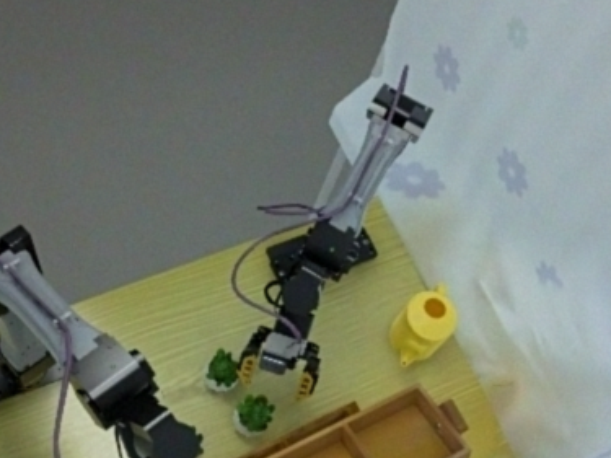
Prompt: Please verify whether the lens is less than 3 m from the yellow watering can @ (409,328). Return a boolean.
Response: True

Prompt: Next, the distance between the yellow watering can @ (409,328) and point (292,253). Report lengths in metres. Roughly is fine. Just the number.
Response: 0.3

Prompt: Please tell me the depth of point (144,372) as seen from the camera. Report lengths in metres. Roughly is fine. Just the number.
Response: 1.2

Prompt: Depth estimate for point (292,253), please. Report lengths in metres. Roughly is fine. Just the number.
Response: 1.8

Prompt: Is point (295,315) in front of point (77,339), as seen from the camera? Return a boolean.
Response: False

